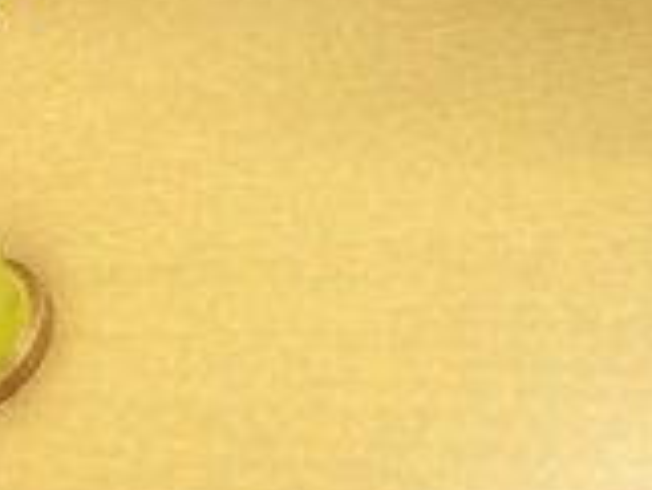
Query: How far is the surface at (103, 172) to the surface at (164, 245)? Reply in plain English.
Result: I get 0.045 m.
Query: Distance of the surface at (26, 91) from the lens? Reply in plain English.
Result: 0.314 m, roughly.
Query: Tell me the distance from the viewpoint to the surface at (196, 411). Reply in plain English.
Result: 0.211 m.
